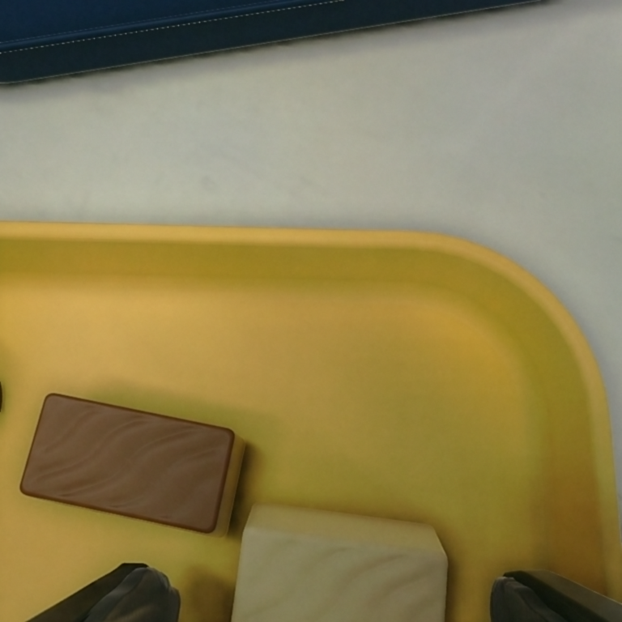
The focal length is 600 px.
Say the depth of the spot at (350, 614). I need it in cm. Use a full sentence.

From the lens, the spot at (350, 614) is about 9.6 cm away.

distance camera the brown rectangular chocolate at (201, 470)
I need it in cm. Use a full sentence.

In this image, the depth of the brown rectangular chocolate at (201, 470) is roughly 10.2 cm.

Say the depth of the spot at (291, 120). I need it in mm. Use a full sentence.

The z-distance from the camera to the spot at (291, 120) is 139 mm.

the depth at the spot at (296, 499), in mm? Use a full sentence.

Relative to the camera, the spot at (296, 499) sits at a depth of 117 mm.

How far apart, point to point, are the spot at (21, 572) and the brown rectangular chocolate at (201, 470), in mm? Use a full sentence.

In the real scene, the spot at (21, 572) and the brown rectangular chocolate at (201, 470) are separated by 45 mm, point to point.

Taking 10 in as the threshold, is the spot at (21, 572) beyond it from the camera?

no

